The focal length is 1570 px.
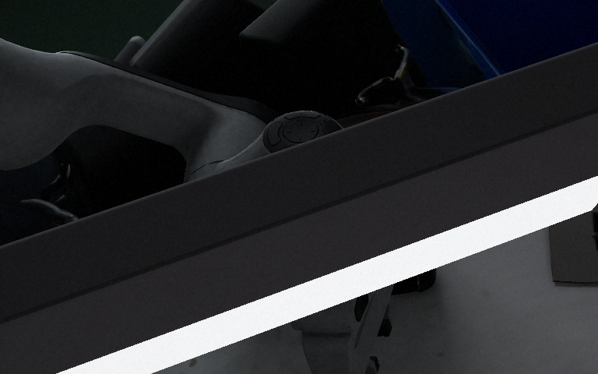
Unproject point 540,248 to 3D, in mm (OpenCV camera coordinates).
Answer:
(318, 82, 2066)

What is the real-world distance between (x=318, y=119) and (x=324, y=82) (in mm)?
781

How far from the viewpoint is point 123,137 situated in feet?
7.38

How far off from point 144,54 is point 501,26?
838 mm

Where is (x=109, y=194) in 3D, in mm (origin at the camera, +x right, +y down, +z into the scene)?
(-269, 10, 2225)

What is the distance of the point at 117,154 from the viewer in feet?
7.34

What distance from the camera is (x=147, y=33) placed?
3.46 metres

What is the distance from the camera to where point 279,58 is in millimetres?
2161

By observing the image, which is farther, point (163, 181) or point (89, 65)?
point (163, 181)

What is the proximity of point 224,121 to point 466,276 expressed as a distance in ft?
2.14

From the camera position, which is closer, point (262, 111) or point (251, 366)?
point (262, 111)

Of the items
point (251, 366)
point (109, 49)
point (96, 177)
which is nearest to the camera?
point (251, 366)

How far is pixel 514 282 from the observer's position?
2.03 metres

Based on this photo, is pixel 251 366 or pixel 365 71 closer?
pixel 251 366

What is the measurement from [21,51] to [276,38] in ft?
2.68

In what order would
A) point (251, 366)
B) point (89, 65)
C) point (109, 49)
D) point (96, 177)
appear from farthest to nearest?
point (109, 49) > point (96, 177) > point (251, 366) > point (89, 65)

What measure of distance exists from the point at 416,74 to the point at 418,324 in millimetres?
440

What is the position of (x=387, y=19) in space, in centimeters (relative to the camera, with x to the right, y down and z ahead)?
(12.9, -24.5, 229.5)

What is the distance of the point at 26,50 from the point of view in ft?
4.54

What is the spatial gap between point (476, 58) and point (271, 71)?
1.154 ft

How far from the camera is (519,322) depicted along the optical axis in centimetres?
198.8

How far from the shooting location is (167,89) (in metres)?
1.48

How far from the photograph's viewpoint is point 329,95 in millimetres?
2181
